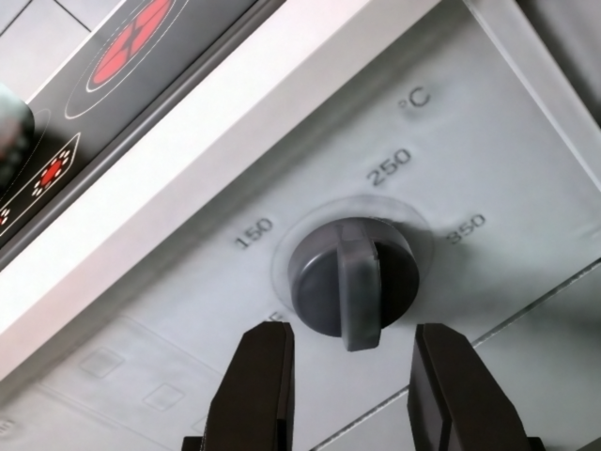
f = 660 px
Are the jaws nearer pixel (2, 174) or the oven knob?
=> oven knob
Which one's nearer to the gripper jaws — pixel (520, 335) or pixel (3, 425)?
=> pixel (520, 335)
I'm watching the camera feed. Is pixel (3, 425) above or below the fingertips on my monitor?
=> below
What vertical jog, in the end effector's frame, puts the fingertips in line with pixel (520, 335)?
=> 3.8 cm down
